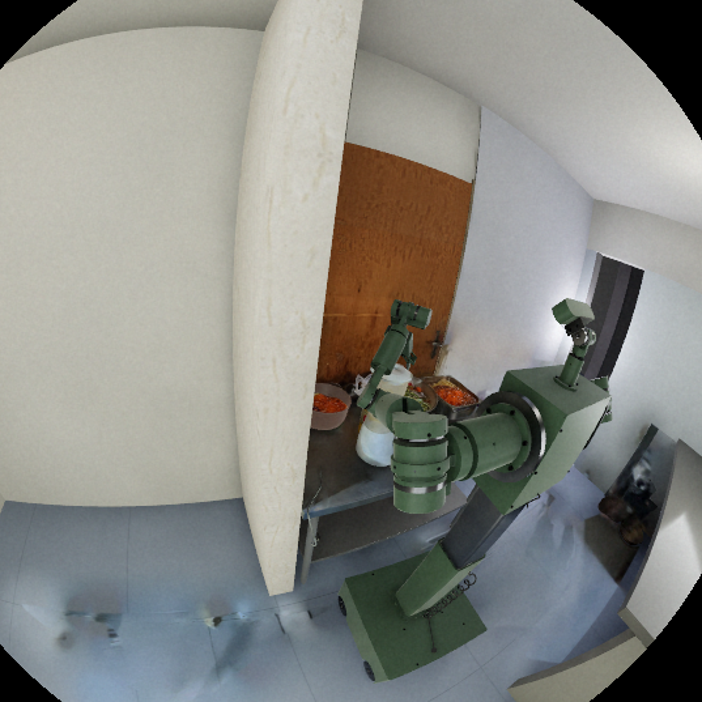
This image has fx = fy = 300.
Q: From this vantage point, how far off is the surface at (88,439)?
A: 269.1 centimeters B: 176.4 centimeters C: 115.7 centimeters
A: C: 115.7 centimeters
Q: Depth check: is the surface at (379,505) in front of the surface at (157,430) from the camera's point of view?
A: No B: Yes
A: A: No
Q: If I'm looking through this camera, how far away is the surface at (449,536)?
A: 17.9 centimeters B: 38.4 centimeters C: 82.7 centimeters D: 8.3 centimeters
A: C: 82.7 centimeters
